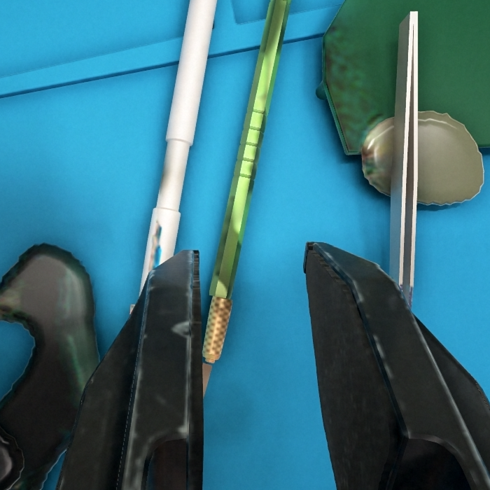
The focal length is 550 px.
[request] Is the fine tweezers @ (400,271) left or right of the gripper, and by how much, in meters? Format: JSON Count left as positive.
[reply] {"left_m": -0.047}
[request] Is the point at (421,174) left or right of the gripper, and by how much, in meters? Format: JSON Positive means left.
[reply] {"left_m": -0.055}
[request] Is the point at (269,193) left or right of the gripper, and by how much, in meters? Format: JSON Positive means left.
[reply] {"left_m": -0.012}
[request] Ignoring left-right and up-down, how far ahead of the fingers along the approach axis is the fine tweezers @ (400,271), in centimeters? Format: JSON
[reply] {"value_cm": 3.6}
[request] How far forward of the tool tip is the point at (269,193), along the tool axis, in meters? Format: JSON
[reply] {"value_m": 0.061}
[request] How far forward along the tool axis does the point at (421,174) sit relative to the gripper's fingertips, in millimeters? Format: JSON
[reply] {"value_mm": 56}
